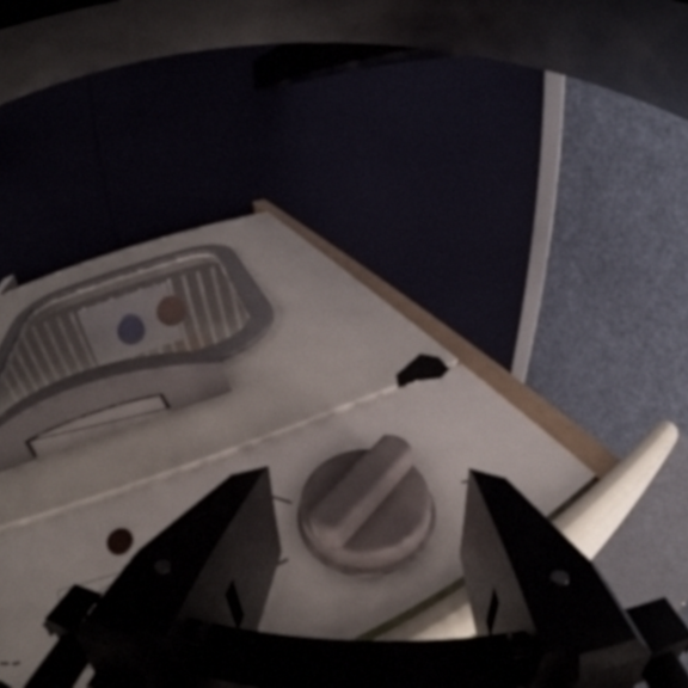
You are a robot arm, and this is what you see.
[request] Homework: in the wrist camera image, how far above or below the gripper axis is the oven door near [179, 312]? Give it in centimeters.
[reply] 2.9 centimetres up
[request] If I wanted my jaws lined up with the oven door near [179, 312], how far would I slide sideways? Give it in centimeters.
[reply] 12.9 centimetres left
[request] what's the in-plane offset to pixel [449, 395] from the tool tip's line
Give it in centimeters.
[reply] 3.1 centimetres right / 0.0 centimetres up
